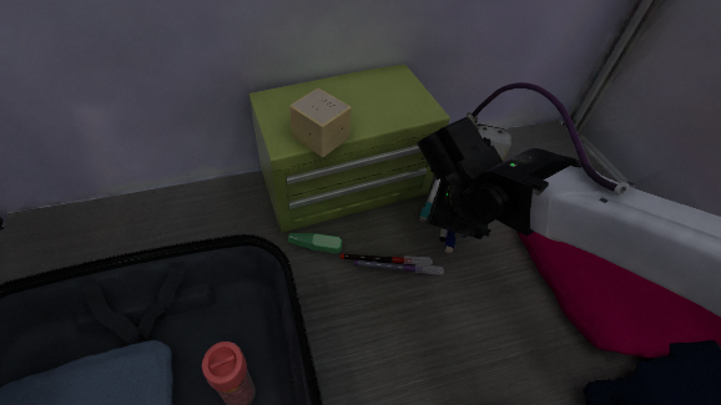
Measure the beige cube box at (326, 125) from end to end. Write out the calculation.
Real span ~ 9.4 cm
Edges: (293, 103), (347, 139)
Span in the image = sqrt((347 - 293)**2 + (139 - 103)**2) = 65 px
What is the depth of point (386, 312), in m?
0.600
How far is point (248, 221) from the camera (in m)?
0.718
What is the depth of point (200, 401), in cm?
50.8
